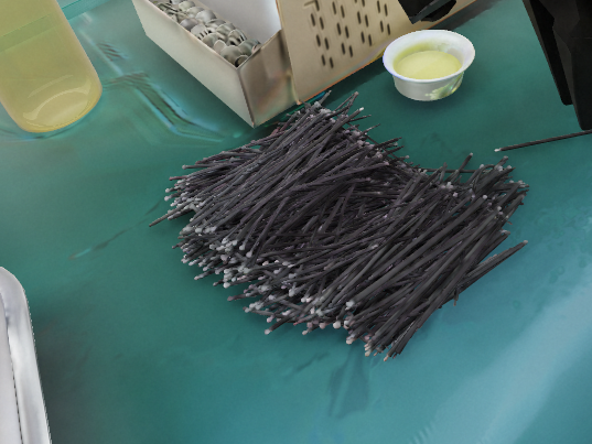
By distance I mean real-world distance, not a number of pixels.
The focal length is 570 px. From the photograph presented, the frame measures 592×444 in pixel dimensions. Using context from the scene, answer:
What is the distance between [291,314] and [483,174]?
13.0 cm

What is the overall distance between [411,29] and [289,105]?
104 millimetres

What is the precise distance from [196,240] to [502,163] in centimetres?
16.9

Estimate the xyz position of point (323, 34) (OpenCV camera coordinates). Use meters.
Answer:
(0.017, -0.115, 0.344)

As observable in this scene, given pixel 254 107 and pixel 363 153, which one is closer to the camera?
pixel 363 153

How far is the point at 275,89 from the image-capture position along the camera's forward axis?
1.138ft

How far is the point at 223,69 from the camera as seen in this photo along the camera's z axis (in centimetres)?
34.1

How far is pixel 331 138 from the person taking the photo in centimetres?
30.9

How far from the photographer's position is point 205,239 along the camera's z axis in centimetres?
29.2

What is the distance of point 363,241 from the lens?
0.27m

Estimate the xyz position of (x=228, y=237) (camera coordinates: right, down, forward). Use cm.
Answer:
(-3.3, 0.8, 27.9)

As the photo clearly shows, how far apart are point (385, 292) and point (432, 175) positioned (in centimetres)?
6.7

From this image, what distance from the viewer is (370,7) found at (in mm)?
354

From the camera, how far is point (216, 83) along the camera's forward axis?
1.207 ft

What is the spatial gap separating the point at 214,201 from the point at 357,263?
78mm

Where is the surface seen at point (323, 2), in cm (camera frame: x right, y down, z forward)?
(1.6, -12.9, 33.1)

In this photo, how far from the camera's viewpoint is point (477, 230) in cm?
28.4

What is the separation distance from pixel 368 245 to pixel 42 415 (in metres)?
0.16

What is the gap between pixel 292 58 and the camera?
1.120 ft

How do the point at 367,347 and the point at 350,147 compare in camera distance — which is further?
the point at 350,147

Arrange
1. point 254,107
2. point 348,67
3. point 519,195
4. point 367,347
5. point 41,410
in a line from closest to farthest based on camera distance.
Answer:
point 41,410
point 367,347
point 519,195
point 254,107
point 348,67

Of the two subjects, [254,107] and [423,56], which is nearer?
[254,107]

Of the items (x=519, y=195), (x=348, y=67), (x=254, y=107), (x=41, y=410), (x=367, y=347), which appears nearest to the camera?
(x=41, y=410)
